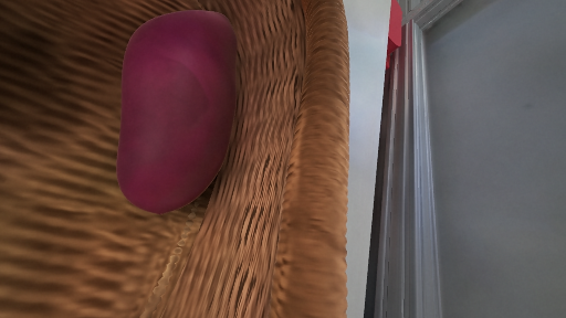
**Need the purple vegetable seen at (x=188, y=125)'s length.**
It measures roughly 83 millimetres.

